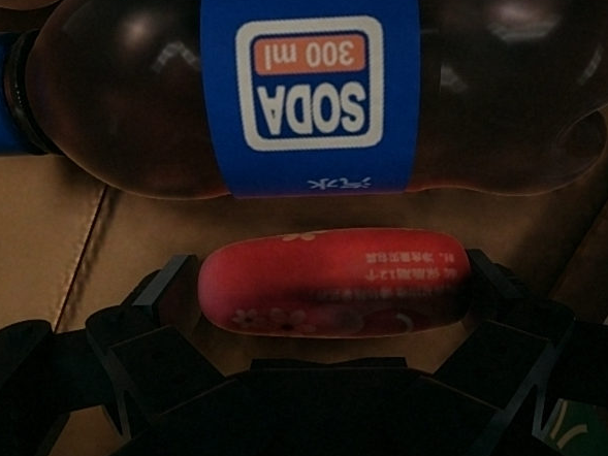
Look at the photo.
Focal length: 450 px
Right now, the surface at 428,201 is 4.3 cm from the gripper tips.
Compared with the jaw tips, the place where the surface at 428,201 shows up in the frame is higher.
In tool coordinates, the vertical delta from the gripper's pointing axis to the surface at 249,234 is 1.1 cm up.
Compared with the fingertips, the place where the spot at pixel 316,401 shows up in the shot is lower.
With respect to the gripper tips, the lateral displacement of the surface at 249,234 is 2.7 cm to the left.
